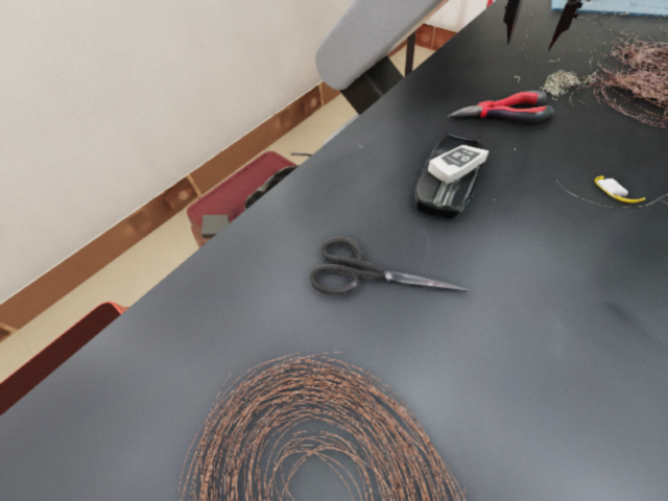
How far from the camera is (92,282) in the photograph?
4.164 feet

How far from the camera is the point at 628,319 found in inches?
11.09

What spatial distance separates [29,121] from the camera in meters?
0.920

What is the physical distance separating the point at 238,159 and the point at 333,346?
55.39 inches

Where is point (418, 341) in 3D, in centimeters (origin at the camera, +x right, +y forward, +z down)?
(7.1, 28.6, 7.8)

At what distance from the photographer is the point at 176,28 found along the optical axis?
1074 mm

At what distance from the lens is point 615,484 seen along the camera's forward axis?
222 mm

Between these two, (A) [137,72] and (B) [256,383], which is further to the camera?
(A) [137,72]

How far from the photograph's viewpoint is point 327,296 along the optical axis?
31.6 centimetres

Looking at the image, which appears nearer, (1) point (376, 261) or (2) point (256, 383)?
(2) point (256, 383)

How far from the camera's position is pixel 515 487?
0.226 m

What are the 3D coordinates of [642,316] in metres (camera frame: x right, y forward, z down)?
(0.259, 0.282, 0.056)

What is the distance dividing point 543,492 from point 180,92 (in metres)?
1.380

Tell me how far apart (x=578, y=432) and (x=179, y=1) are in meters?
1.369

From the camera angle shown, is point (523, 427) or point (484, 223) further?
point (484, 223)

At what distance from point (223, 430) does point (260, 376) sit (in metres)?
0.046

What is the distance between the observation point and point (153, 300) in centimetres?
32.9
